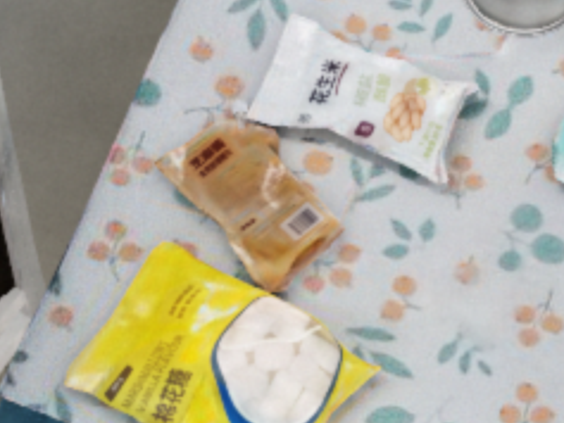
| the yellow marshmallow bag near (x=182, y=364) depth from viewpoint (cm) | 431 |
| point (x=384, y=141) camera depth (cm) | 439 |
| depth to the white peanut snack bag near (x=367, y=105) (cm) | 440 |
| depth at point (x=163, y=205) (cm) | 441 |
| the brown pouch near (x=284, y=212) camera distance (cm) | 437 |
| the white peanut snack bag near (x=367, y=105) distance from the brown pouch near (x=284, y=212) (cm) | 13 |
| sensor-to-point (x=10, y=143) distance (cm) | 470 |
